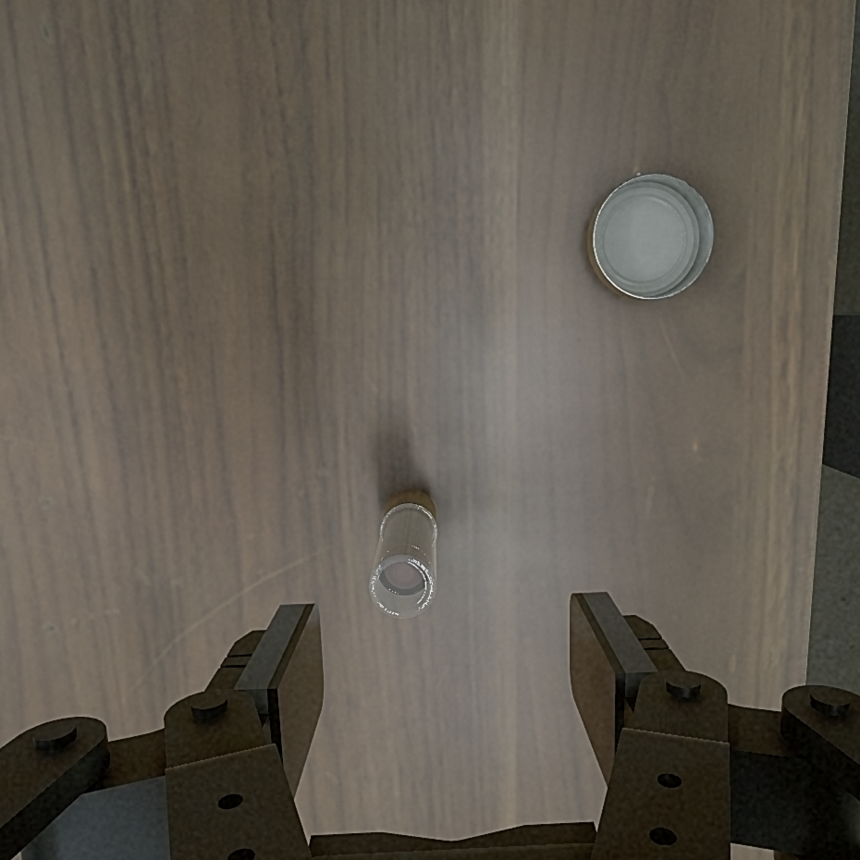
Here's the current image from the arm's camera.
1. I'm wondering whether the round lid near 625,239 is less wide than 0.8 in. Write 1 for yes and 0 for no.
0
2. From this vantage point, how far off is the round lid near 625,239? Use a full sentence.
By my estimate, the round lid near 625,239 is 10.0 in from the camera.
